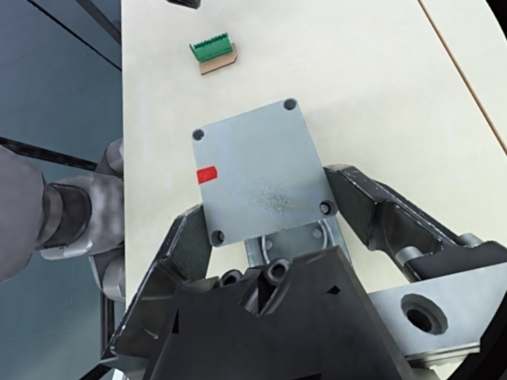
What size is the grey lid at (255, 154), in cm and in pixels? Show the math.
Real span ≈ 7.7 cm
Endpoints: (244, 112), (275, 231)
Apparent span = √((275 − 244)² + (231 − 112)²) = 123 px
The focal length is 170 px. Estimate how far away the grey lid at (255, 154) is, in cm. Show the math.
Depth = focal length × real span / apparent span = 170 × 7.7 / 123 = 10.6 cm
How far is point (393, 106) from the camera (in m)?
0.175
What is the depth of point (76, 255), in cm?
25.0
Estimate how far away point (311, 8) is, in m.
0.216
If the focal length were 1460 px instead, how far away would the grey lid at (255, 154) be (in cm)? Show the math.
Depth = focal length × real span / apparent span = 1460 × 7.7 / 123 = 91.4 cm
